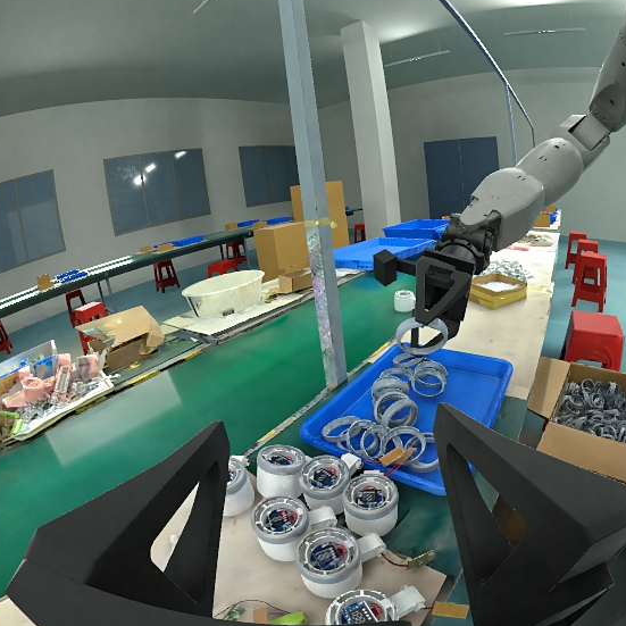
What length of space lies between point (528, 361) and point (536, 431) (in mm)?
993

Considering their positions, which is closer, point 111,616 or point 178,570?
point 111,616

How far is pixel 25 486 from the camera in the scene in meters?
0.38

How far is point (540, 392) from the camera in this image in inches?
34.18

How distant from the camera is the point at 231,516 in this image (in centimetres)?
34.9

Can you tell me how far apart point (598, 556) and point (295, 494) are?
379 millimetres

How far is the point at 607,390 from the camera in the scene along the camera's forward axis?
84.3 centimetres

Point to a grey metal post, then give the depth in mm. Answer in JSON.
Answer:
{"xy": [324, 270], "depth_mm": 529}

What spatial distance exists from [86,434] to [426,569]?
0.63 meters

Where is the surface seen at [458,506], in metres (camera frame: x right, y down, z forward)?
(0.044, 0.060, 0.086)

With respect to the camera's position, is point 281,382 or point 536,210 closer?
point 536,210

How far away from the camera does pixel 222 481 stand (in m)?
0.10

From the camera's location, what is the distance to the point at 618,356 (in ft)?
3.10

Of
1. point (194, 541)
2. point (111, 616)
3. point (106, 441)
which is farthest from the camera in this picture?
point (106, 441)

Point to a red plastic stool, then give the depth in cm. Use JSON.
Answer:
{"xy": [603, 345], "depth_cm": 98.5}

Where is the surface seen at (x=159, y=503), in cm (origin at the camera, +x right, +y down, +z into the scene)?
(-3.5, 4.3, 6.3)

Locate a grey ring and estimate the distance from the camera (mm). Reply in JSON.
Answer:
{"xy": [411, 322], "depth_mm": 349}

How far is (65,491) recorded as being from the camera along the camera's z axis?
0.39 metres

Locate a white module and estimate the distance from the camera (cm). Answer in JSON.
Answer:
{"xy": [362, 604], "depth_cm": 19.5}

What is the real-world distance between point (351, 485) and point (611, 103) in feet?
2.56

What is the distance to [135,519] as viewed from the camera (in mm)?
53
